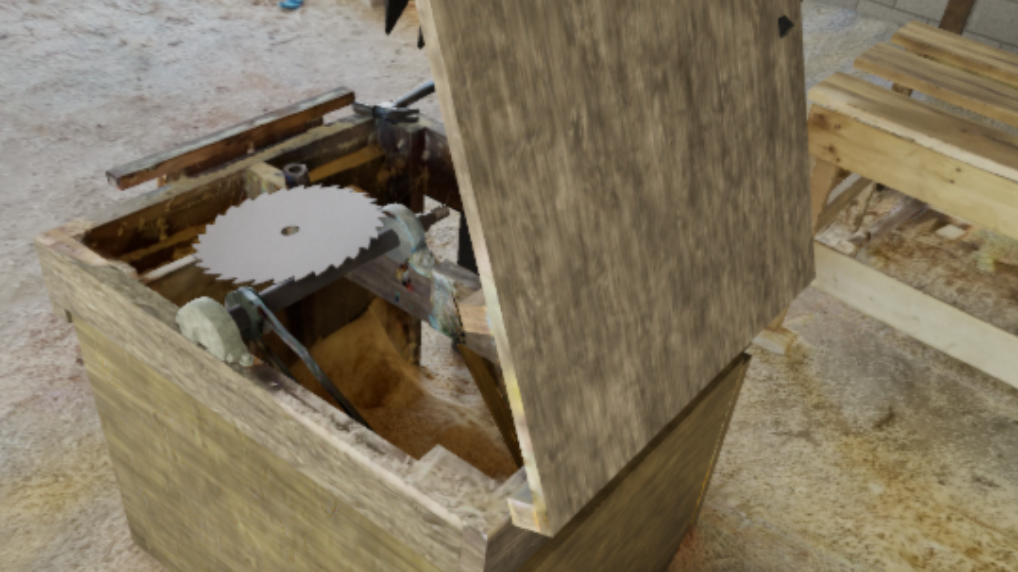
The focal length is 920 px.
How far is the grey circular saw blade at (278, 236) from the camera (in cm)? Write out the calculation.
True size: about 28.9 cm
Edge pixels: (200, 251), (383, 217)
Size in pixels = sqrt((383 - 200)^2 + (251 - 217)^2) = 186 px
Depth = focal length * true size / size in pixels = 920 * 28.9 / 186 = 142.9 cm
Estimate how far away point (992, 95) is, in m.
2.30
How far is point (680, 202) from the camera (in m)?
1.20
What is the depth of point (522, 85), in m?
0.92
